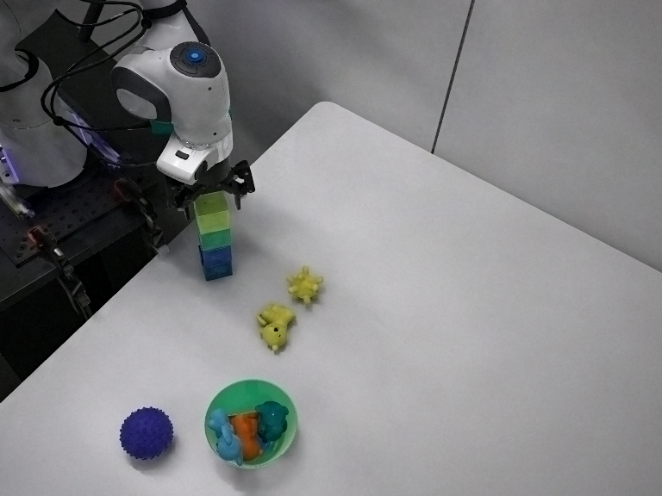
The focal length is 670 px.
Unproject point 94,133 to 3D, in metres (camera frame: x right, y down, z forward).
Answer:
(-0.480, -0.232, 1.363)

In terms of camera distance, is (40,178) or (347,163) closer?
(40,178)

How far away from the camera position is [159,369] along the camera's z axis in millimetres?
1228

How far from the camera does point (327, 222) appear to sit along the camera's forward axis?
145.1cm

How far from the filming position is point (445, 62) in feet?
4.570

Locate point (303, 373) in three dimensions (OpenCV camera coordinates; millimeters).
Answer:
(-50, 232, 1243)

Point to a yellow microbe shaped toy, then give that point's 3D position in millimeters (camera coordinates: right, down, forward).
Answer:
(300, 288), at (-59, 79, 1293)

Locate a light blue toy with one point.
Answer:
[229, 447]

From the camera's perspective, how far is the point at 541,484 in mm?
1152

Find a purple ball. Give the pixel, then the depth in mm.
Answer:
(139, 437), 1074 mm

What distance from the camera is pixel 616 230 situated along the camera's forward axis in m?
1.429

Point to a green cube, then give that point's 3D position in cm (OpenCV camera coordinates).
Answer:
(210, 244), at (-22.3, -0.7, 124.7)

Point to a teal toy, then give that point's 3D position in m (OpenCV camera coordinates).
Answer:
(268, 424), at (-0.103, 0.291, 1.109)

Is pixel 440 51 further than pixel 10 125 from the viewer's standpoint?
Yes

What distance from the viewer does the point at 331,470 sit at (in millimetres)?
1142

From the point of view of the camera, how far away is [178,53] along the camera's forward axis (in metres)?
0.926

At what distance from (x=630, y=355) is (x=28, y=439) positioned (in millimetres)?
1117

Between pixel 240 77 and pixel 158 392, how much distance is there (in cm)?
95.5

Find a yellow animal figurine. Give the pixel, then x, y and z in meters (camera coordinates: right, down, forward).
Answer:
[278,319], at (-0.099, 0.134, 1.270)

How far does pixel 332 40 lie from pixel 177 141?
64.5 cm

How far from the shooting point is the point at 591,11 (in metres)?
1.143

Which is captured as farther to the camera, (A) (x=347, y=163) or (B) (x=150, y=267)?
(A) (x=347, y=163)

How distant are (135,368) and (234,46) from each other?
91.8 centimetres
